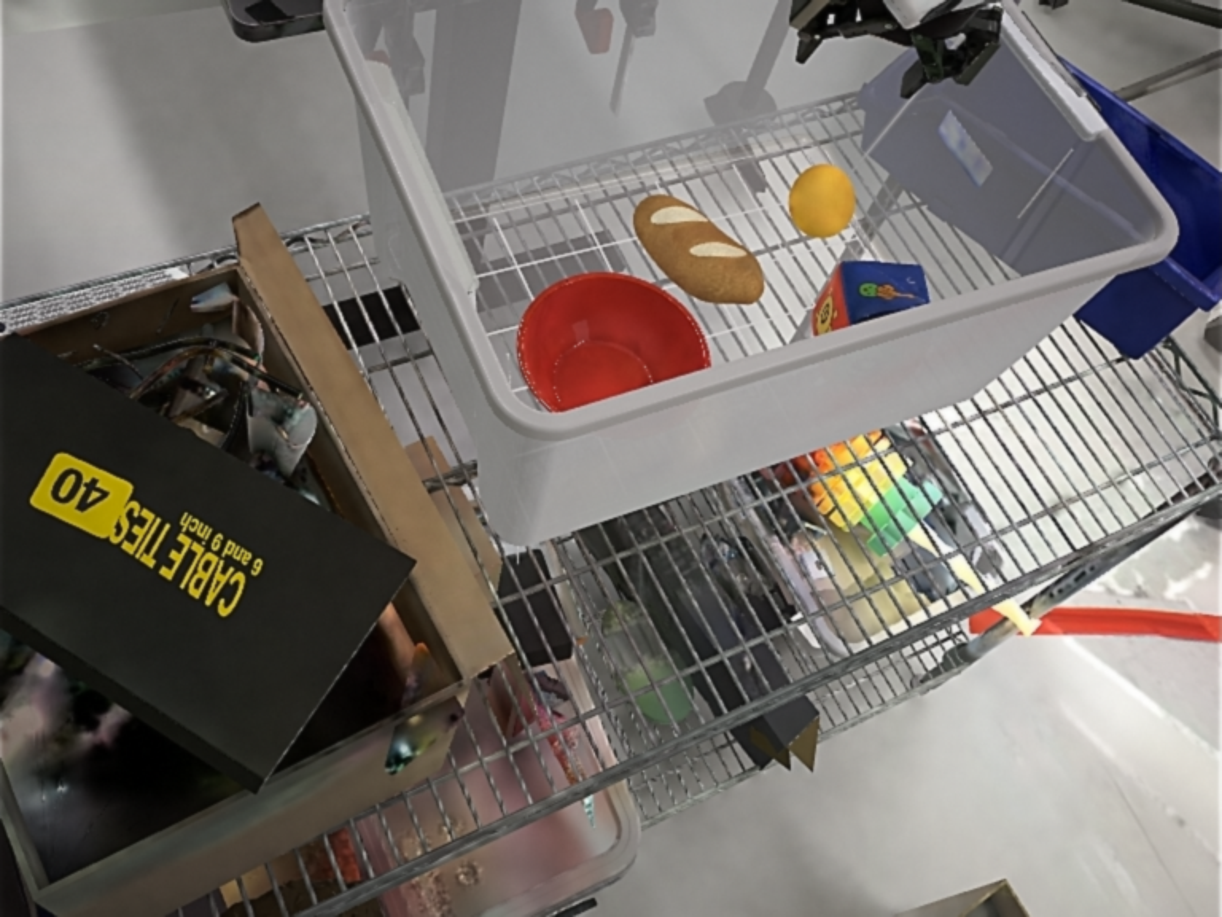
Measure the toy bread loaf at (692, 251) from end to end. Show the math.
Real size ≈ 13.7 cm
Opposite edges: (636, 207), (755, 302)
Apparent size = √((755 - 636)² + (302 - 207)²) = 152 px
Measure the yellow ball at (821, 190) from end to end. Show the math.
Real size ≈ 6.7 cm
Opposite edges: (821, 164), (821, 238)
Apparent size = 238 - 164 = 74 px
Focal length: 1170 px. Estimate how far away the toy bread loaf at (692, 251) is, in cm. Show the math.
Depth = focal length · real size / apparent size = 1170 · 13.7 / 152 = 105.5 cm
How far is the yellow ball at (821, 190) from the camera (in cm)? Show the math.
Depth = focal length · real size / apparent size = 1170 · 6.7 / 74 = 105.9 cm
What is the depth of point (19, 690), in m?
0.644
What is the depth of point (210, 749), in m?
0.551
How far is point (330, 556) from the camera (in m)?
0.635
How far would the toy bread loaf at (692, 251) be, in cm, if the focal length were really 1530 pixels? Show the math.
Depth = focal length · real size / apparent size = 1530 · 13.7 / 152 = 137.9 cm
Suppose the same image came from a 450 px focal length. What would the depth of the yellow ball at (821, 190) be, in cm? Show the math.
Depth = focal length · real size / apparent size = 450 · 6.7 / 74 = 40.7 cm
